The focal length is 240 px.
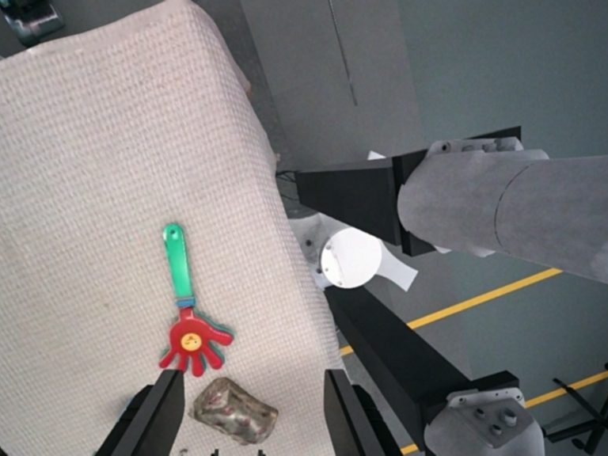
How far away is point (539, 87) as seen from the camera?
1313 mm

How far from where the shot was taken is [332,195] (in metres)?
0.693

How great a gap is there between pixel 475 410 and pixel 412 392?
10.7 cm

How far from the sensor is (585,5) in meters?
1.283

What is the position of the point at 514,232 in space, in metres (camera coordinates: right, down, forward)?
(0.205, 0.004, 0.285)

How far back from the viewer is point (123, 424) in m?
0.067

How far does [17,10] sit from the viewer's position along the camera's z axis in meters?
0.654

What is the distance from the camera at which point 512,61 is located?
4.090ft

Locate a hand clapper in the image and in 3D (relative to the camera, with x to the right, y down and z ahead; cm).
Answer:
[188,329], at (-19.5, 16.8, 37.1)

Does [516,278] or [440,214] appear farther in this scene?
[516,278]

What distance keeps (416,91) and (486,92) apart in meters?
0.335

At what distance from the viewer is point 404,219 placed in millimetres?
426

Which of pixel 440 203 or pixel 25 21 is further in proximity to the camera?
pixel 25 21

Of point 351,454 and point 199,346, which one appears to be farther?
point 199,346

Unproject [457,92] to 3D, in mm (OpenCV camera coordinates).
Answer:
(651, -602, 1207)

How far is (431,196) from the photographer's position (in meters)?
0.376

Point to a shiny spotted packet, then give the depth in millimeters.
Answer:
[229,408], 406 millimeters

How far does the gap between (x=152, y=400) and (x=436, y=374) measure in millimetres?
712

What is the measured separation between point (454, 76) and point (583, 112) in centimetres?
71.1
